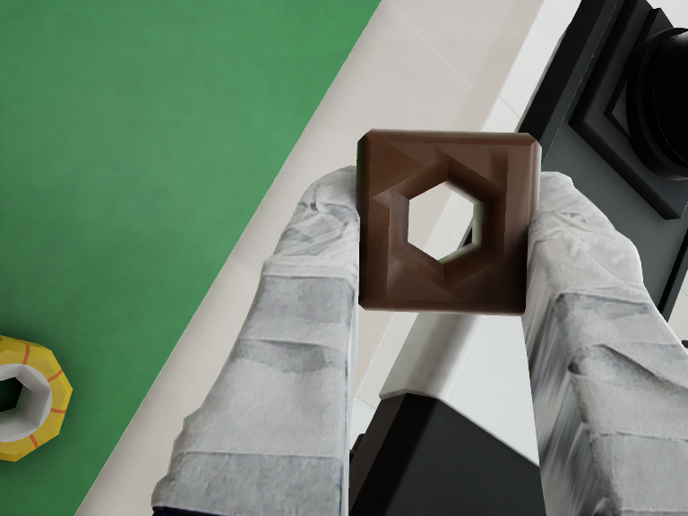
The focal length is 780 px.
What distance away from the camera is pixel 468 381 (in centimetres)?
38.9

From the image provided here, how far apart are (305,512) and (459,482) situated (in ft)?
1.097

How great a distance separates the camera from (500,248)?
4.30 inches

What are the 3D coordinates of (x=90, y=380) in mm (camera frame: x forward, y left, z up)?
(215, 70, -34)

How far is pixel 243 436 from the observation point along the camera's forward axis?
75mm

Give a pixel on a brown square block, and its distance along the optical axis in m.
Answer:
(506, 162), 0.108 m

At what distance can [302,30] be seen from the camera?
0.251m

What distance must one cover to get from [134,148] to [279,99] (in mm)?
51

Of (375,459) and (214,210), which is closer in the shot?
(214,210)

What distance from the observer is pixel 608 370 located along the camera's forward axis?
8.3 cm

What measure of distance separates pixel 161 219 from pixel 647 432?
0.569 feet

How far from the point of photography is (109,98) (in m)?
0.215

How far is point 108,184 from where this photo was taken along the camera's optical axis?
0.216 metres

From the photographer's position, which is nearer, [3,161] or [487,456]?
[3,161]

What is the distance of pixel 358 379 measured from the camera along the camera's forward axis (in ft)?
0.918

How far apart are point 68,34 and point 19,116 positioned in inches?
1.03

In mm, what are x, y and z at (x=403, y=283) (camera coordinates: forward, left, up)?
(110, -8, -4)

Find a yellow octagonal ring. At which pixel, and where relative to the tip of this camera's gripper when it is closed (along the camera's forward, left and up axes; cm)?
(42,399), offset (7.0, 8.9, -4.6)

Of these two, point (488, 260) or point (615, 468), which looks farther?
point (488, 260)
